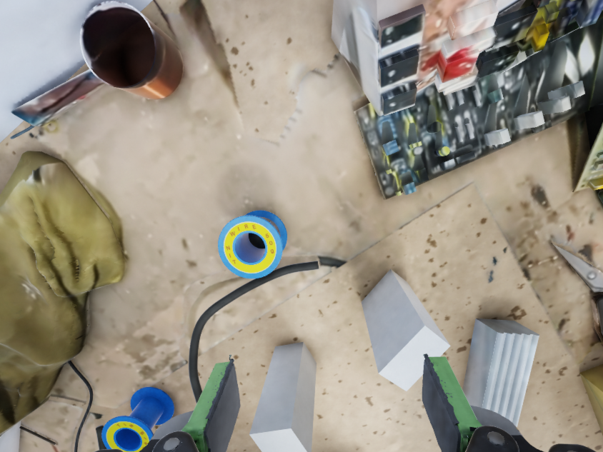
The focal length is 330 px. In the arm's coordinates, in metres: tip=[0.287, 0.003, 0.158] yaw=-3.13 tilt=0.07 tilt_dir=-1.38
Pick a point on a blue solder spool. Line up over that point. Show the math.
Blue solder spool: at (231, 249)
Spot straight below the gripper: (328, 265)
Gap right in the image ≈ -0.075 m
Gap up in the image ≈ 0.030 m
Image right, in the arm's axes = (cos(yaw), sin(yaw)) = (cos(-3.13), sin(-3.13)) = (-1.000, -0.012)
Image up, in the arm's axes = (-sin(yaw), cos(yaw)) = (0.012, -1.000)
Move = gap right × image right + gap up × image up = -0.075 × (-1.000, -0.012) + 0.030 × (0.012, -1.000) = (0.075, -0.029) m
Goal = tip + move = (0.287, 0.003) + (0.075, -0.029) = (0.362, -0.026) m
Length of the move = √(0.075² + (-0.029)²) = 0.080 m
Lined up before moving (within 0.02 m)? 0.080 ≥ 0.02, so no
